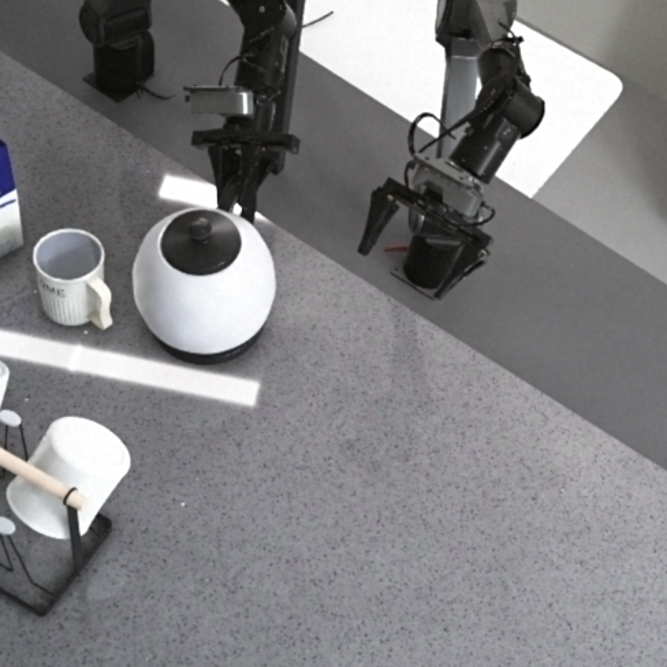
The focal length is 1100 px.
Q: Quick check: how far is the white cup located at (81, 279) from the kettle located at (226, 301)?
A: 0.6 ft
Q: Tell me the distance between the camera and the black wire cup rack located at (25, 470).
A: 3.6 ft
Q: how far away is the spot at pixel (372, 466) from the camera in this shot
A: 4.4 ft
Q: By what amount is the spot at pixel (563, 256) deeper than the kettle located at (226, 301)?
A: 1.3 ft
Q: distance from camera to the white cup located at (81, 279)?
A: 4.4 ft
